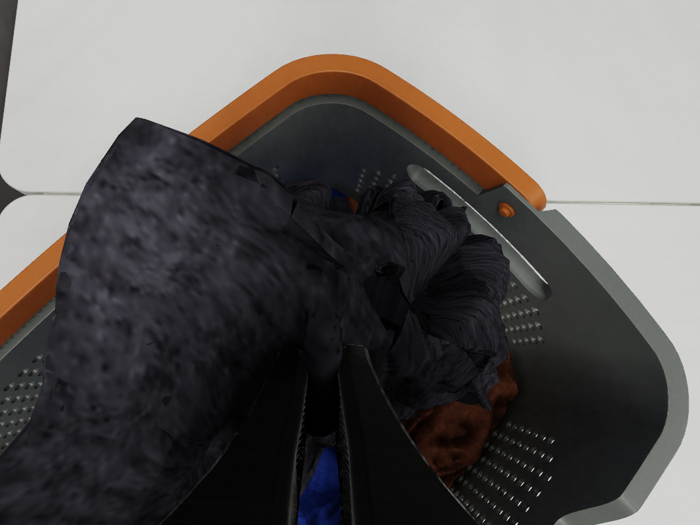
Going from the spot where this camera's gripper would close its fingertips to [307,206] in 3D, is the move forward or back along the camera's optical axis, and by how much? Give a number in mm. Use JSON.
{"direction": "forward", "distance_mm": 29}

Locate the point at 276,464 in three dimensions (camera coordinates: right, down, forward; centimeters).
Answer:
(-1.3, 3.5, 8.8)

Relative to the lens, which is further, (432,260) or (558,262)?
(558,262)

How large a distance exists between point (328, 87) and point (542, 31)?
322 millimetres

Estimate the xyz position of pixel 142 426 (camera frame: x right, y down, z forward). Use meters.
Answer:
(-0.052, 0.041, 0.125)

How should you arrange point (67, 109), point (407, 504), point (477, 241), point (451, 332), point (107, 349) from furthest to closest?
point (67, 109)
point (477, 241)
point (451, 332)
point (107, 349)
point (407, 504)

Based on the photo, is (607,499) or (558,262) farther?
(558,262)

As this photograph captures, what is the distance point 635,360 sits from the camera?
25.8 cm

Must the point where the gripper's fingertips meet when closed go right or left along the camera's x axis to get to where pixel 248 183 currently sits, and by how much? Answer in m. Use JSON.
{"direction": "left", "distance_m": 0.019}

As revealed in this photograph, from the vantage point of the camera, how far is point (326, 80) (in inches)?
10.34

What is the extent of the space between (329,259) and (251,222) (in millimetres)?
22

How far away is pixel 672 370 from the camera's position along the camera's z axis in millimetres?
241

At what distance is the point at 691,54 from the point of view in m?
0.502

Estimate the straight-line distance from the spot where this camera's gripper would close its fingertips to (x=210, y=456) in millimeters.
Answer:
54

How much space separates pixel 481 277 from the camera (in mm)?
211

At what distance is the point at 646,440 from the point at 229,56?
42.8 centimetres

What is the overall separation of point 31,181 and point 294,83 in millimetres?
302

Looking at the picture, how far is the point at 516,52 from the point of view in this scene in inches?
19.19

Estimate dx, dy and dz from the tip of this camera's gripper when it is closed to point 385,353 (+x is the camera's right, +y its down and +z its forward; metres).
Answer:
(0.018, -0.002, 0.023)

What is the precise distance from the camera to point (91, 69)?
1.478 feet

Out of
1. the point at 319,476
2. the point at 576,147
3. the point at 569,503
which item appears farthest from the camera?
the point at 576,147

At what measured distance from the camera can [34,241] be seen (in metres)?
0.419

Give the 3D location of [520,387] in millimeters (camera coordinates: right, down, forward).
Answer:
(125, 92, 383)

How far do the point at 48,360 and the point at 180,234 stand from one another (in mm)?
42

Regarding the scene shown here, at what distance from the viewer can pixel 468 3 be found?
1.617 feet

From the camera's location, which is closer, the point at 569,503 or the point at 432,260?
the point at 432,260

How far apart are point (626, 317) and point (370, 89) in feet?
0.544
